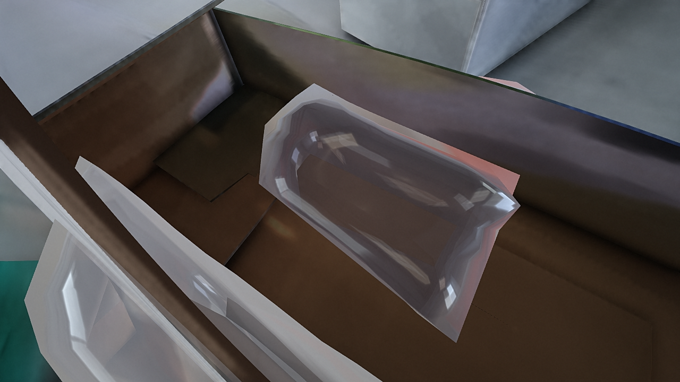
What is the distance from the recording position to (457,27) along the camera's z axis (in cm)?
12.0

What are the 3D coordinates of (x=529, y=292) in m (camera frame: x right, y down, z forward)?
(0.056, 0.030, 0.082)

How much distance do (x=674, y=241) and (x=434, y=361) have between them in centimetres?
7.6

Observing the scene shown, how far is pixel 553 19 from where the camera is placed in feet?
0.523

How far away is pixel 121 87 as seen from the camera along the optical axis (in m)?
0.100

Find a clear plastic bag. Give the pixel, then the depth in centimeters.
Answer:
(373,188), 7.7 centimeters

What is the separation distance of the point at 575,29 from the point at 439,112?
0.149 meters

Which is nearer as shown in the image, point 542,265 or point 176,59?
point 542,265

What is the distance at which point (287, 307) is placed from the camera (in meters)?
0.089

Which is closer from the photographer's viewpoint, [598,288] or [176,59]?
[598,288]

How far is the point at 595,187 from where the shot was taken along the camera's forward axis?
81mm

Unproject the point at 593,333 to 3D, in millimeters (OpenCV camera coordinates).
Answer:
(68, 39, 75)

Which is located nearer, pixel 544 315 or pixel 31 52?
pixel 544 315

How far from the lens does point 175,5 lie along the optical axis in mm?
225

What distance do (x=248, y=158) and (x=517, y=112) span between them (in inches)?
3.89

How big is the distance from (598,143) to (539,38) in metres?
0.132

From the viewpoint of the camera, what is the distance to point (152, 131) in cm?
11.6

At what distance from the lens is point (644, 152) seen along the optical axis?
0.068 m
